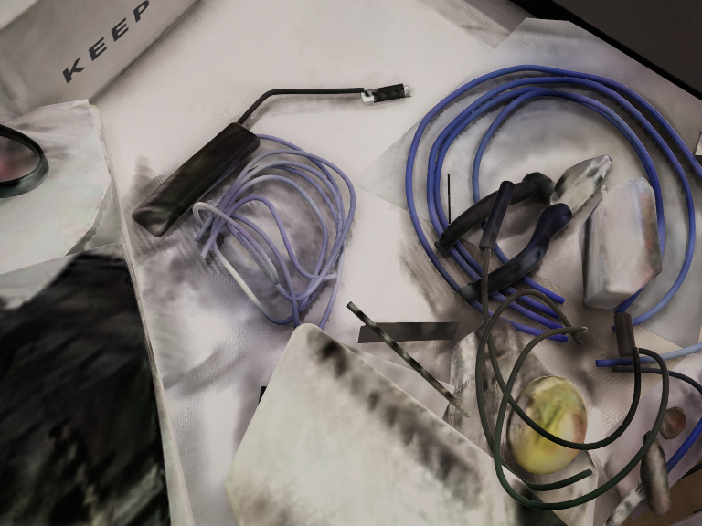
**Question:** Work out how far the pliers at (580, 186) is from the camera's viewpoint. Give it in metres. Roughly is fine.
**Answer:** 0.55 m

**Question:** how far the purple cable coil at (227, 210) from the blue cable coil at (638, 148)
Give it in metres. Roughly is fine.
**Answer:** 0.32 m

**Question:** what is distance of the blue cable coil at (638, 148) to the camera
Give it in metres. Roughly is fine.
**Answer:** 0.57 m

